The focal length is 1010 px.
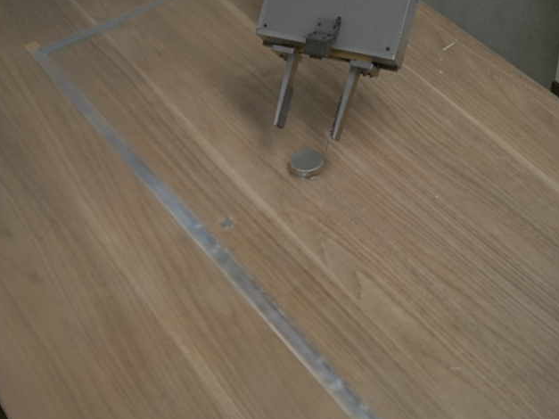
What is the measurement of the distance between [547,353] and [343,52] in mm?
393

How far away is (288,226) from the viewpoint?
3.603 ft

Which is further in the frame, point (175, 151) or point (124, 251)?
point (175, 151)

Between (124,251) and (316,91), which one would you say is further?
(316,91)

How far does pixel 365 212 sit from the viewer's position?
3.635ft

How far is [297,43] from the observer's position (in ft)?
3.749

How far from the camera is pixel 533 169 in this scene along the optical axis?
114.3 centimetres

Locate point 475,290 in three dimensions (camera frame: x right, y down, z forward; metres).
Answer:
(0.198, 0.082, 1.022)

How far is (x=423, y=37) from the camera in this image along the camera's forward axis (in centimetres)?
133.2

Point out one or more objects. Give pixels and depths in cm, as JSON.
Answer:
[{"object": "bottle cap", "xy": [304, 164], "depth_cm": 114.9}]

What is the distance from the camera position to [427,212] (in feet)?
3.619

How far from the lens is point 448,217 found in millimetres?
1096

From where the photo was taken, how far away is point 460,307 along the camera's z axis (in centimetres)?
100.7

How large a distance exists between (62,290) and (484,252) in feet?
1.449

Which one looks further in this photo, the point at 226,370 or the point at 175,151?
the point at 175,151

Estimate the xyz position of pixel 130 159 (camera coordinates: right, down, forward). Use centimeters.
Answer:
(-17.5, -5.9, 118.9)

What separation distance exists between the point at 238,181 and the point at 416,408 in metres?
0.357

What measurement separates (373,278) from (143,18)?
1.860 ft
